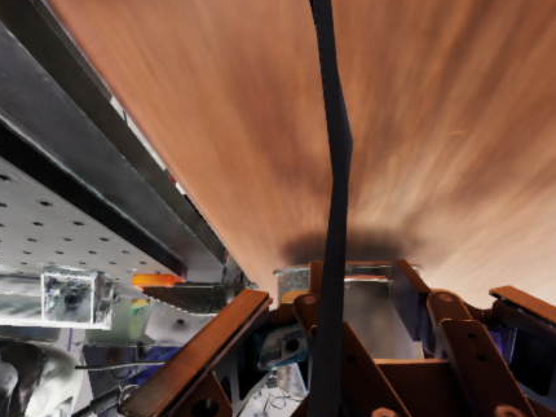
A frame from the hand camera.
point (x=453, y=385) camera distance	82 millimetres
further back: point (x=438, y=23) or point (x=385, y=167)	point (x=385, y=167)
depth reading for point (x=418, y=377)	85 millimetres
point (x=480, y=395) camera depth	69 millimetres
